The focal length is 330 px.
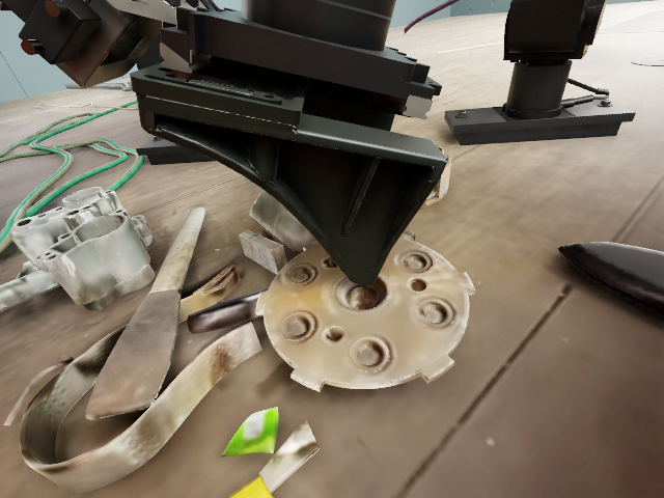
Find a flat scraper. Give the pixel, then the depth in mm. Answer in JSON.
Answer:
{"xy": [131, 358], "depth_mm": 176}

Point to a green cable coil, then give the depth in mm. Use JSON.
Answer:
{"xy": [119, 150], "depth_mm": 576}

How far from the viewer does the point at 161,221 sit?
0.355 m

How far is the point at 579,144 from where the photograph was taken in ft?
1.314

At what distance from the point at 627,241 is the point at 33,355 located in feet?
1.424

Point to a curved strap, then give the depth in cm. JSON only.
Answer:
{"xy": [49, 416], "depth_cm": 17.1}

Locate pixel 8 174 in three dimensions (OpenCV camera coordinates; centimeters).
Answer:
(-54.2, -12.4, 54.7)

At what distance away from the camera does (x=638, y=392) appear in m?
0.159

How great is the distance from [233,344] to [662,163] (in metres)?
0.453

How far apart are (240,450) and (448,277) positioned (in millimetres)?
133

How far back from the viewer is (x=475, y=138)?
16.97 inches

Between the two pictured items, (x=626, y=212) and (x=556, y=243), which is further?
(x=626, y=212)

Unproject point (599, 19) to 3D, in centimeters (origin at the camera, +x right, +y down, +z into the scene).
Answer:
(27.0, -23.2, 33.0)

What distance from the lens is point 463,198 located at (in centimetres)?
32.6

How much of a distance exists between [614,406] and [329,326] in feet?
0.462

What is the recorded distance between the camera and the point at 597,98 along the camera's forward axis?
0.417 m

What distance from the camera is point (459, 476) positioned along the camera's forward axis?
0.139 meters

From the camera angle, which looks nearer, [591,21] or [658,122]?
[591,21]

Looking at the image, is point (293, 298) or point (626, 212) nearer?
point (293, 298)

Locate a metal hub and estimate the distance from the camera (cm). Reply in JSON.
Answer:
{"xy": [302, 322], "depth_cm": 16.7}

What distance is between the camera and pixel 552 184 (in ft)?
1.083
